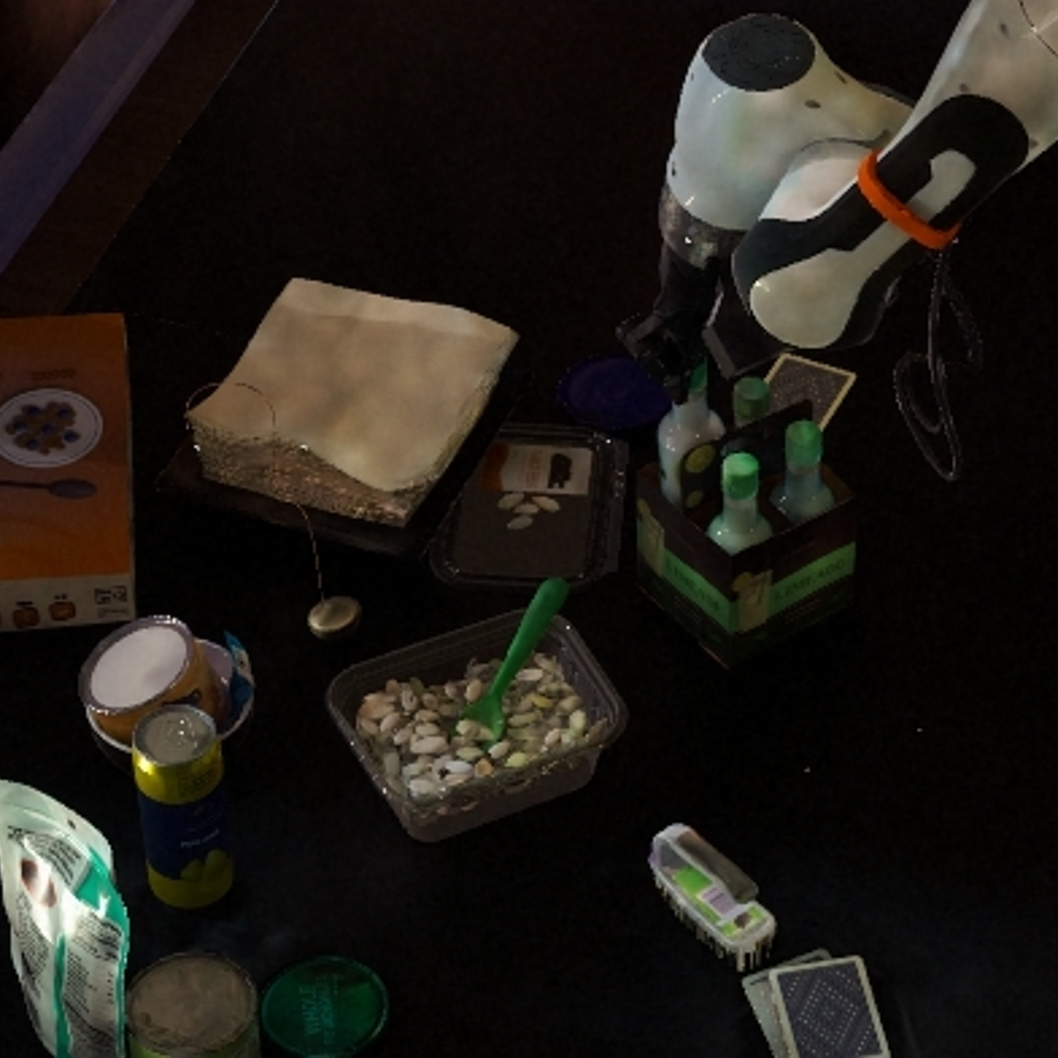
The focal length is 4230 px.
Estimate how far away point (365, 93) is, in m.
3.502
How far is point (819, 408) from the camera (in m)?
3.220
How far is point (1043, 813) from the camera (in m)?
2.920
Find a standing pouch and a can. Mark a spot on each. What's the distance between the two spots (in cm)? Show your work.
Standing pouch: pixel (39, 838), depth ~ 268.6 cm
Can: pixel (184, 770), depth ~ 275.4 cm
Gap across the image ~ 9.1 cm
Depth gap = 275.4 - 268.6 = 6.8 cm
Straight-line distance = sqrt(gap across the image**2 + depth gap**2) = sqrt(9.1**2 + 6.8**2) = 11.4 cm
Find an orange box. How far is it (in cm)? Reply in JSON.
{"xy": [17, 549], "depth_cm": 302.5}
